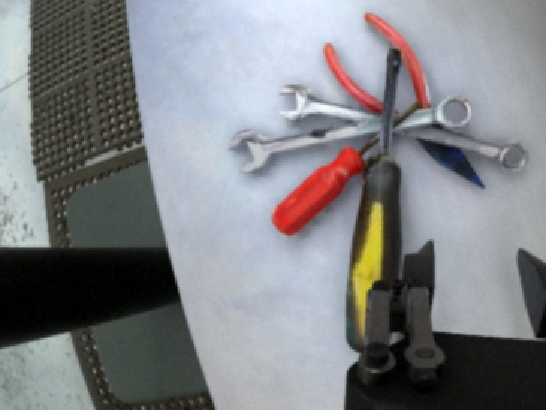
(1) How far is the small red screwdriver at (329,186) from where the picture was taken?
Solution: 252 mm
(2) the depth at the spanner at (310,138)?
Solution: 268 mm
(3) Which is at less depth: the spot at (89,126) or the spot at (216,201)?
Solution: the spot at (216,201)
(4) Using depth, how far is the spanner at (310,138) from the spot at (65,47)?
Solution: 1560 mm
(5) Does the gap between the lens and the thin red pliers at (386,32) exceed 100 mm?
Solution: yes
